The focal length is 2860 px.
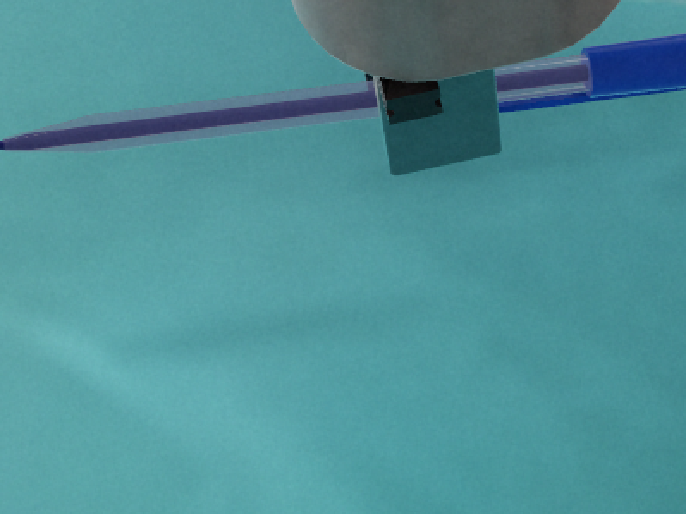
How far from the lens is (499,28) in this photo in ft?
1.16

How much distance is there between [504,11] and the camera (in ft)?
1.15

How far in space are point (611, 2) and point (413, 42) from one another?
2.7cm

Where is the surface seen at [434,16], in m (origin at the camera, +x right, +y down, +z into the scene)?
(0.011, -0.029, 0.348)

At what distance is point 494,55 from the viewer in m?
0.36

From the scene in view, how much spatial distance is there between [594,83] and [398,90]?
0.13 m

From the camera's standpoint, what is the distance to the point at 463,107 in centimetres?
47.1

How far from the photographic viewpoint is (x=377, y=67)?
358mm

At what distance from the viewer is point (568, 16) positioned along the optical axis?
0.35 m

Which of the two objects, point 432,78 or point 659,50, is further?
point 659,50

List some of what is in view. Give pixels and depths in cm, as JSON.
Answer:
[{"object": "blue pen", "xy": [91, 128], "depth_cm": 47.7}]

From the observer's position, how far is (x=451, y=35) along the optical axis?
0.35 metres

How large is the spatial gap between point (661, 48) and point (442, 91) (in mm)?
45

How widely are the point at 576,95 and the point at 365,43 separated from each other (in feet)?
0.47

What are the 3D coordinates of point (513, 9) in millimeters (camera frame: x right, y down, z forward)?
(21, -30, 349)

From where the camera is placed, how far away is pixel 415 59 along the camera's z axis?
13.96 inches

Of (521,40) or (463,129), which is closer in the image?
(521,40)
